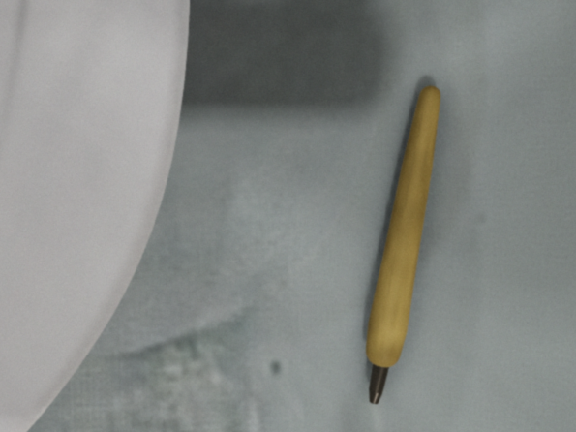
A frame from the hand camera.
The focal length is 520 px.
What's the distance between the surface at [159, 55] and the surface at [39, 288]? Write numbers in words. Six centimetres.
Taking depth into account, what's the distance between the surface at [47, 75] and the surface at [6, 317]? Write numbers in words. Six centimetres.
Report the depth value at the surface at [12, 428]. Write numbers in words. Twelve centimetres.
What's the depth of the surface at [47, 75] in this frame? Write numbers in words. Twelve centimetres.
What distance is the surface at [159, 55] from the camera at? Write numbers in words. Twelve centimetres.
